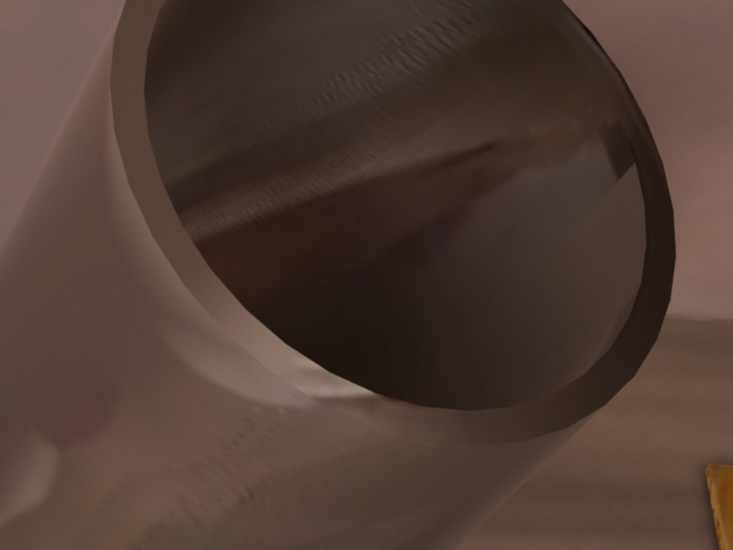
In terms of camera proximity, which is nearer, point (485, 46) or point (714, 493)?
point (485, 46)

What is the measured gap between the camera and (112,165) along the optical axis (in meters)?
0.365

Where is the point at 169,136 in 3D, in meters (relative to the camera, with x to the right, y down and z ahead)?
(-0.040, -0.028, 0.468)

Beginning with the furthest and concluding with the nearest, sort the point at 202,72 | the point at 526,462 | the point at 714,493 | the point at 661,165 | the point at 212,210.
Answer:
1. the point at 714,493
2. the point at 212,210
3. the point at 202,72
4. the point at 661,165
5. the point at 526,462

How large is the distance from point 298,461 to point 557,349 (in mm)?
75

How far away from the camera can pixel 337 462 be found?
1.192ft

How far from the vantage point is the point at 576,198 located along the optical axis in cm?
42.6

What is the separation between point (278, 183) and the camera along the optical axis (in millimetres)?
489

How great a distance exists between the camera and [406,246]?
480mm

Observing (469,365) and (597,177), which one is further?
(469,365)

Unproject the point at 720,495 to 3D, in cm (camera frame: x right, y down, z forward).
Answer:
(8.9, 5.6, 58.3)

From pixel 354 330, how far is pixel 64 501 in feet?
0.361

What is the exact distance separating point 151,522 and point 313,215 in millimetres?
113

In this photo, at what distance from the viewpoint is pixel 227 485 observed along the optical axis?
0.379m

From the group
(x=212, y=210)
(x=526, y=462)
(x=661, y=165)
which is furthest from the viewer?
(x=212, y=210)

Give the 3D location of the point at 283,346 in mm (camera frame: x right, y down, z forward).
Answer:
(-13, 11, 354)

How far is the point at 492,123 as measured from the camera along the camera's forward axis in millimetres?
443

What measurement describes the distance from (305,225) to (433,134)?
0.051 metres

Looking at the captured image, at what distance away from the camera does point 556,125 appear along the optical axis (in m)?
0.428

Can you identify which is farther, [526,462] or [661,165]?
[661,165]

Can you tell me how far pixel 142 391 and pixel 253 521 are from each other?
1.17 inches

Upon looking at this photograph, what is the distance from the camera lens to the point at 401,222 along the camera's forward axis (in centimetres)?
47.7

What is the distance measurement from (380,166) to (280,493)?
11.3 cm
